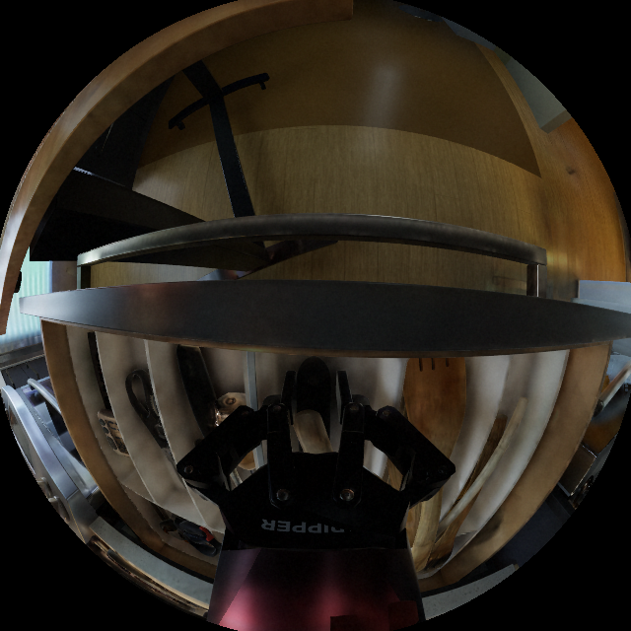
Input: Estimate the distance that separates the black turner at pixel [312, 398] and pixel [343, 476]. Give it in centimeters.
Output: approximately 8.7 cm
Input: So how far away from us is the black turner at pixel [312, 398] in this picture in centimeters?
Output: approximately 16.2 cm
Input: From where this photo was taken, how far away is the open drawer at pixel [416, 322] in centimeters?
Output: approximately 5.8 cm
